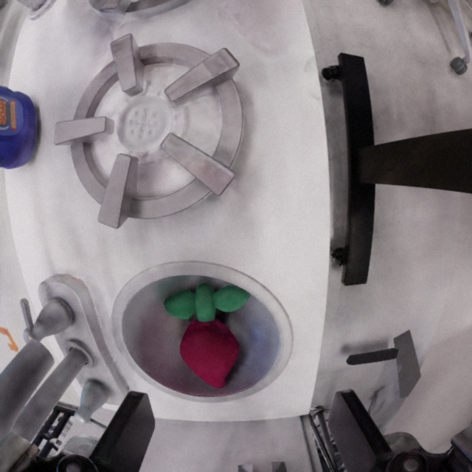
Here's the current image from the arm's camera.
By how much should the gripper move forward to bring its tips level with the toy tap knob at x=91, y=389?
About 82mm
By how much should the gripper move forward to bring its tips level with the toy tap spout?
About 29mm
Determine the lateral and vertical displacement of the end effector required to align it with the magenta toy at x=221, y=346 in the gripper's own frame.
Left 15mm, then down 42mm
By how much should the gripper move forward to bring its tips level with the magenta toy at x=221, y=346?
About 116mm
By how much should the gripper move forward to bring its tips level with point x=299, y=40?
About 66mm
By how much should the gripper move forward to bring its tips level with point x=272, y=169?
About 82mm
